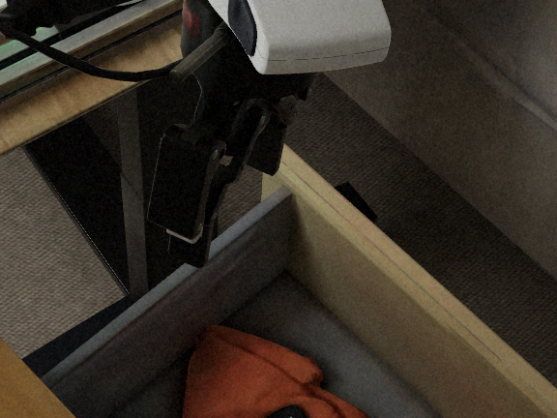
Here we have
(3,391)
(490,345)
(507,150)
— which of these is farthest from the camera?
(507,150)

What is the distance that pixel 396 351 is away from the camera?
4.263ft

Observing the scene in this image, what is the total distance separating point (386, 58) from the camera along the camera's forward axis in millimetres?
1825

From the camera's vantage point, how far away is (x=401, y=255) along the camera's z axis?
3.913ft

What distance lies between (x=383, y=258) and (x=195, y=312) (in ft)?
0.640

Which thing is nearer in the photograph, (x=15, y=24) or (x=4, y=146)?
(x=15, y=24)

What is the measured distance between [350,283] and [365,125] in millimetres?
827

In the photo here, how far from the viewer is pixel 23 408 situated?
41.75 inches

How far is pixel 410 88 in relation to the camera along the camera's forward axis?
1824 mm

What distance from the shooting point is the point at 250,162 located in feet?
2.712

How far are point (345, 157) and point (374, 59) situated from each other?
1.427 meters

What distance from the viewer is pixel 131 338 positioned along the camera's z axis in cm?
120.6

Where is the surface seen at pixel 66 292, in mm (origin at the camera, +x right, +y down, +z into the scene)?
(-298, 118, 1925)

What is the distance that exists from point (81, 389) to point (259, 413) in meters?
0.175

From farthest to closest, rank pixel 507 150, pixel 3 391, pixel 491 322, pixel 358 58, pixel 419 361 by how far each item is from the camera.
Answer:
pixel 491 322 > pixel 507 150 > pixel 419 361 > pixel 3 391 > pixel 358 58

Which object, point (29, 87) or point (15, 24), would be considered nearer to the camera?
point (15, 24)

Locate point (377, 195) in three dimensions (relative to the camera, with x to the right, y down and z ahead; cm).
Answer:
(14.6, -1.9, 202.7)

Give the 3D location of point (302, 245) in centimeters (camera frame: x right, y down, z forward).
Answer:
(2.3, 3.5, 131.6)

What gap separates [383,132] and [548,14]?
555 millimetres

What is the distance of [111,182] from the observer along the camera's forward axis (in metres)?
1.903

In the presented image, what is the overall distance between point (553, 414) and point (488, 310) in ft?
2.690

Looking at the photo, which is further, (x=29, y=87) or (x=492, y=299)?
(x=492, y=299)

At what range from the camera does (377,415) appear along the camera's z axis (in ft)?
4.294
